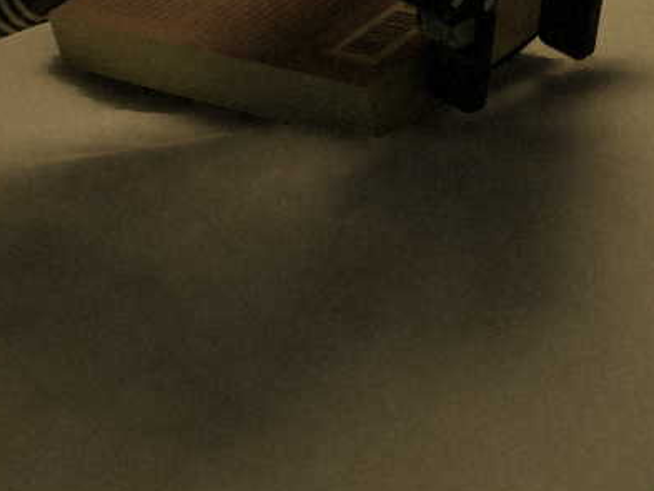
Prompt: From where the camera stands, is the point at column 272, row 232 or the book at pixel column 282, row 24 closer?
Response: The point at column 272, row 232

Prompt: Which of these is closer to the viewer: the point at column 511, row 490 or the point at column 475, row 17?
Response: The point at column 511, row 490

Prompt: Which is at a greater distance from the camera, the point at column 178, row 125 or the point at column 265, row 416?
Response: The point at column 178, row 125

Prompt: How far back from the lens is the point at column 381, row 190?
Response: 24.2 inches

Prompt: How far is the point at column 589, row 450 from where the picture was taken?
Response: 21.5 inches

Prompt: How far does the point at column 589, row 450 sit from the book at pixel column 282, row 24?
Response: 8.6 inches

